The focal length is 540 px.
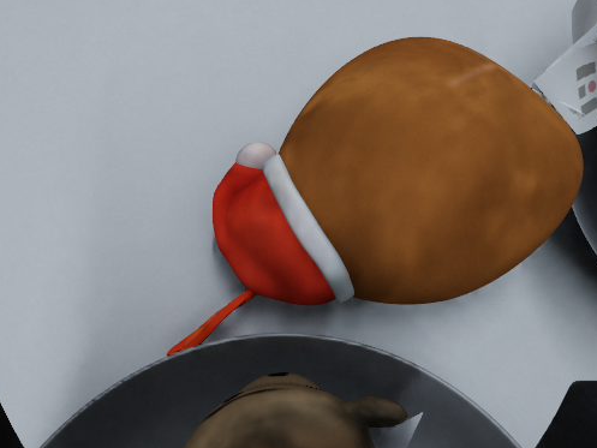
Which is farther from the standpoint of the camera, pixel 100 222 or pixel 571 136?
pixel 100 222

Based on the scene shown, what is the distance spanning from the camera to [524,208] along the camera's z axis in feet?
0.559

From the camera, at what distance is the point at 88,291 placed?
0.230 metres

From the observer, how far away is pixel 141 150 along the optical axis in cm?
25.5

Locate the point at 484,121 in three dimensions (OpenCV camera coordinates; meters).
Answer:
(0.055, -0.030, 0.161)

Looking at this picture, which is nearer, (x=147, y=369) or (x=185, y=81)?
(x=147, y=369)

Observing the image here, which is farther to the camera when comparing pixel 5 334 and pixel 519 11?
pixel 519 11

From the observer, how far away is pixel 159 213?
0.244 m

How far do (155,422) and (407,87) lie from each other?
13.7cm

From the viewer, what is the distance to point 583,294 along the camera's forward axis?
23.8cm

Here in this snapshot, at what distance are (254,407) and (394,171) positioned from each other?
0.079 meters

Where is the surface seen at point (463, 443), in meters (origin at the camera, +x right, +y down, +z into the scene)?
(0.052, 0.070, 0.169)

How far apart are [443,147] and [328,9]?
16.2 centimetres

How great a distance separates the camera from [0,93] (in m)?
0.263

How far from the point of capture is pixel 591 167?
0.640 feet

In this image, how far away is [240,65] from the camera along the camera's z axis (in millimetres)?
275

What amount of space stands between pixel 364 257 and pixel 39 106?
0.606 feet

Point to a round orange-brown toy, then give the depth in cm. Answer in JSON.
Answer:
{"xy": [365, 219], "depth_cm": 16.5}
